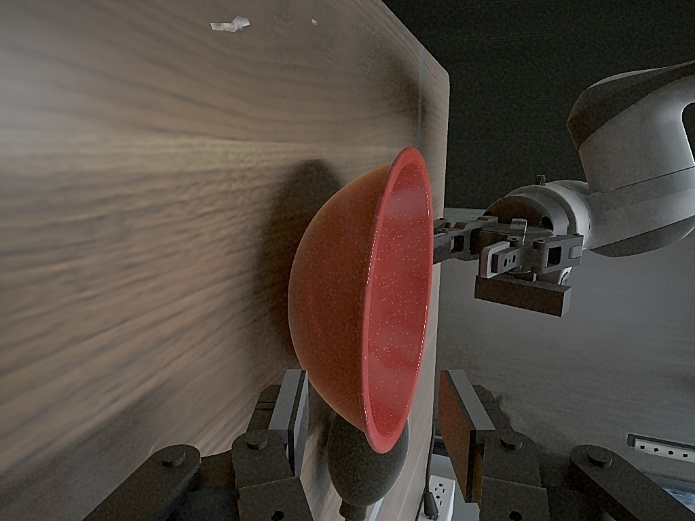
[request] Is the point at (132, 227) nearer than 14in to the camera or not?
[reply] yes
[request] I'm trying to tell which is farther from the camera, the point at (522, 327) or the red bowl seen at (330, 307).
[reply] It would be the point at (522, 327).
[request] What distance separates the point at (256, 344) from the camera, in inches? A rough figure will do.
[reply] Somewhere near 9in.
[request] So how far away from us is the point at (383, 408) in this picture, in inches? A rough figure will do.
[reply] About 11in from the camera.
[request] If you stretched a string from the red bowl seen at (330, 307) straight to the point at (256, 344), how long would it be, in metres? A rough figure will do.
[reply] It's about 0.04m.
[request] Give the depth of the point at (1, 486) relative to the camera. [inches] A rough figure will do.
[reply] 4in, roughly.
